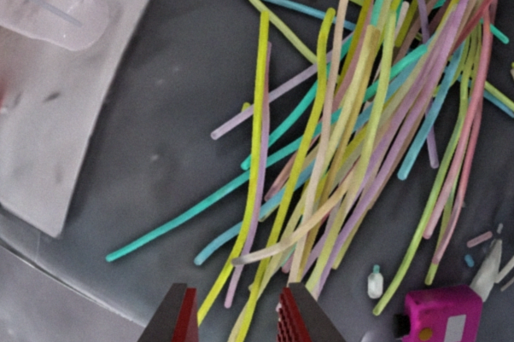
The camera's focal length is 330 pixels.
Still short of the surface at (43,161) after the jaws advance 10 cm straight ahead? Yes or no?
yes
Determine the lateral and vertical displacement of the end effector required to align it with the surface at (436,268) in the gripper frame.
right: 17.1 cm, down: 4.1 cm
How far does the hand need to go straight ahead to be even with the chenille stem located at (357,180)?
around 12.6 cm
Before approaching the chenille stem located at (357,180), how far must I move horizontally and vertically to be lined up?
right: 8.8 cm, up: 3.2 cm
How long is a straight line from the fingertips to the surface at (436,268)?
around 21.7 cm
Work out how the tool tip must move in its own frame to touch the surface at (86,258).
left: 14.5 cm, down: 5.3 cm, forward: 19.6 cm
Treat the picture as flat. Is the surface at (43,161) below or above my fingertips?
above
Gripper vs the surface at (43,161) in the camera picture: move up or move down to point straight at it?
up
